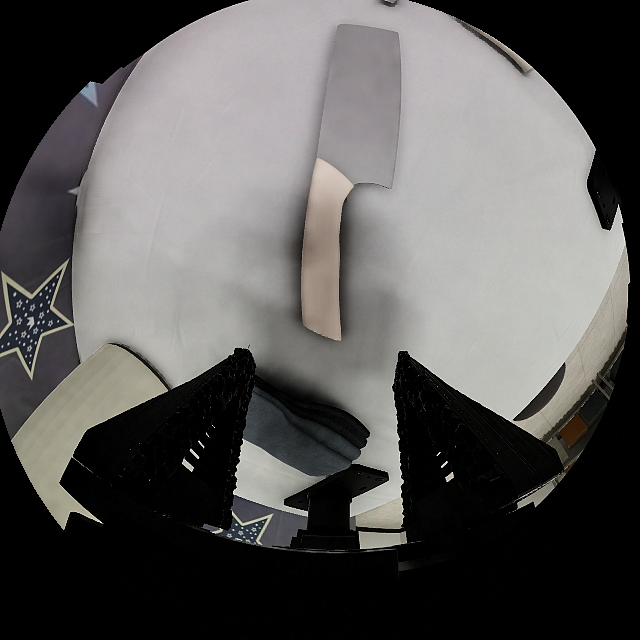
3D dist the grey cloth at [275, 417] to point [149, 154]: 24.3 centimeters
spatial distance point [192, 337] to the grey bladed knife at [356, 121]: 20.6 centimeters
the grey bladed knife at [356, 121] observed depth: 10.1 centimeters
point [376, 288] camera depth: 15.2 centimeters
relative depth point [166, 355] wrt point [149, 154]: 7.9 centimeters
